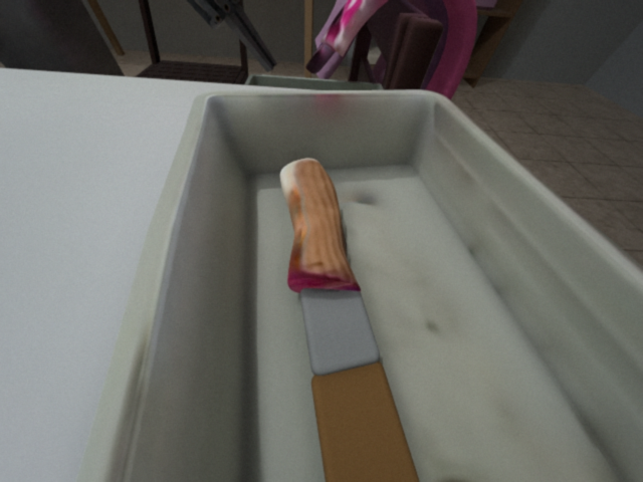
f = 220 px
Is the camera more than 16cm away from the brown-handled brush at [346, 357]? Return a boolean. -> false
Checking: how far is the point at [393, 459] from the point at [235, 78] in cm? -> 123.8cm
So which is further, the point at [350, 208] or the point at [207, 315]? -> the point at [350, 208]
